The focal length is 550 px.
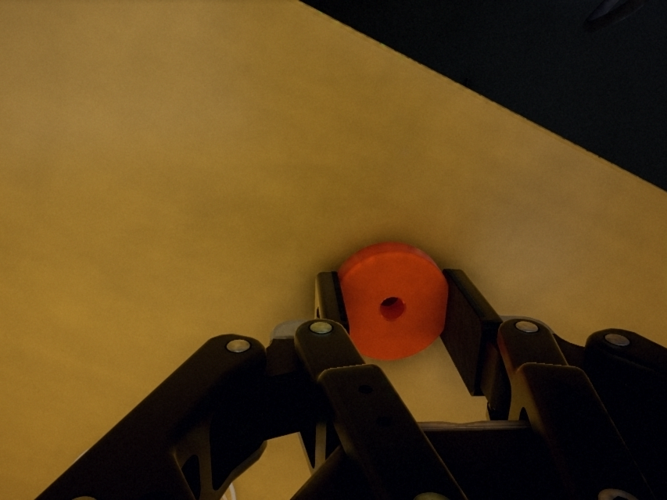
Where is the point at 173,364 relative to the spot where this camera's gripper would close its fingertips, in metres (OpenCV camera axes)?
(-0.068, 0.022, 0.004)

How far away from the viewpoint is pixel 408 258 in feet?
0.522

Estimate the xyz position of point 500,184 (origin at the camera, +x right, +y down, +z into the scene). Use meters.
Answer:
(0.049, -0.019, 0.165)

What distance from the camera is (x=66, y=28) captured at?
0.141 m

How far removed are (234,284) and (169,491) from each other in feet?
0.309

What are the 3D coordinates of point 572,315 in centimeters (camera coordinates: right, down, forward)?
(7.8, 2.1, 18.2)

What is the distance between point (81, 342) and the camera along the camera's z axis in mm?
172

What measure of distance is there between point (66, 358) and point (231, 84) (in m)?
0.101

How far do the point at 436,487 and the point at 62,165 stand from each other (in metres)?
0.131

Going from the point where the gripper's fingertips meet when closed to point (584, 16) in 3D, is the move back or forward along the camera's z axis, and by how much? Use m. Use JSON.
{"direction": "forward", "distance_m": 0.984}

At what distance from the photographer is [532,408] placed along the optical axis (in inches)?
3.82

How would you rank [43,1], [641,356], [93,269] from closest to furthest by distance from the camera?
[641,356] → [43,1] → [93,269]

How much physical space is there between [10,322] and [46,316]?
0.037 feet

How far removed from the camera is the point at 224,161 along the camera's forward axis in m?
0.156

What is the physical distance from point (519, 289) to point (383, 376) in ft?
0.306

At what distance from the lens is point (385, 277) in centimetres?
16.1

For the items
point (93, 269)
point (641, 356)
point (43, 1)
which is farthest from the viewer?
point (93, 269)

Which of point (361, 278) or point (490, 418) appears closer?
point (490, 418)

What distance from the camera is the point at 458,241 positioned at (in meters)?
0.170

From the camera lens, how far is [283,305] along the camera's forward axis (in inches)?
6.81

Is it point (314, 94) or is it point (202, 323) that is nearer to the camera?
point (314, 94)

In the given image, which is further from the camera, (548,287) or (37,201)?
(548,287)

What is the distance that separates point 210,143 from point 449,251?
0.257 ft

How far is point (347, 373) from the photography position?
0.328 feet

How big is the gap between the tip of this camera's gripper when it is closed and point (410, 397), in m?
0.040

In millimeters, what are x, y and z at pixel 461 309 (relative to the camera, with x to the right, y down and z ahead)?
(35, 16, 151)

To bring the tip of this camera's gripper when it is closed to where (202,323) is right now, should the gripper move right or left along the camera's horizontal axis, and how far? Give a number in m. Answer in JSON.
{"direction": "left", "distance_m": 0.058}
